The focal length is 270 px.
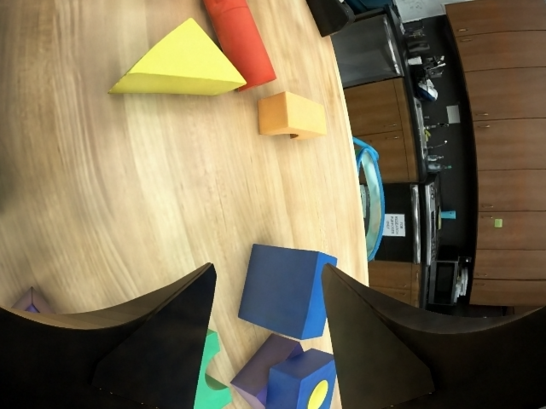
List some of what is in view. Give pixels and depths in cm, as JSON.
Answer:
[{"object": "light orange arch block", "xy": [310, 122], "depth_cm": 27.5}, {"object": "yellow triangular block", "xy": [206, 66], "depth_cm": 17.3}, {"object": "black tape dispenser", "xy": [335, 22], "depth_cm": 36.0}, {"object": "blue block", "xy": [281, 307], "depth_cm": 21.8}, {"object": "purple block", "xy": [255, 372], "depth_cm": 23.5}]

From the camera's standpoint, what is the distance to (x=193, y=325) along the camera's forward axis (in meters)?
0.090

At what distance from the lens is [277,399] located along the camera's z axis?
20.9cm

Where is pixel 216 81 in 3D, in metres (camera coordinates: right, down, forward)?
(-0.043, -0.093, 0.185)

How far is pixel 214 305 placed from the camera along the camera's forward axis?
8.82 inches

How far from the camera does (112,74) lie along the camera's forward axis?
0.504ft

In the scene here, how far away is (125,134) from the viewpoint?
166 mm

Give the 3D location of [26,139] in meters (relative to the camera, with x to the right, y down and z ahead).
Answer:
(-0.150, -0.040, 0.112)

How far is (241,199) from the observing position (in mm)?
253

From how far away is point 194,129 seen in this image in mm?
212

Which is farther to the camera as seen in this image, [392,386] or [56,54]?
[56,54]

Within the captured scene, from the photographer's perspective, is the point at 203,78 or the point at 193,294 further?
the point at 203,78

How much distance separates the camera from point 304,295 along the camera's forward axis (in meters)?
0.209

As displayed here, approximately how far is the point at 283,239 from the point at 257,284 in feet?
0.242

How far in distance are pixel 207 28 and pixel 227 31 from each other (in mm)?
28

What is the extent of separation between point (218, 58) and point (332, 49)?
1.083ft

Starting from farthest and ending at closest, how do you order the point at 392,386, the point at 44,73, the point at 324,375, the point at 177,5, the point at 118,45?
the point at 324,375 > the point at 177,5 > the point at 118,45 > the point at 44,73 > the point at 392,386

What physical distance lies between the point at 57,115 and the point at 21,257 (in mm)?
91
